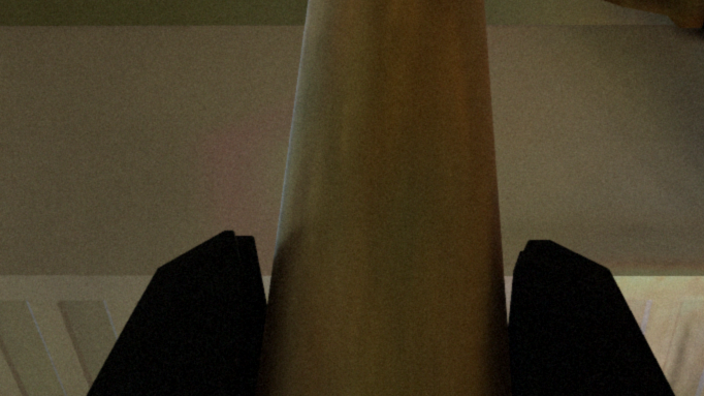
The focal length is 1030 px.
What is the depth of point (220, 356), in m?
0.106
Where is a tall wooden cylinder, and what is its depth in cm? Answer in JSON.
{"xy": [388, 186], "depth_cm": 11.9}
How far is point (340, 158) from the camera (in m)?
0.124
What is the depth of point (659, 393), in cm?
10.2
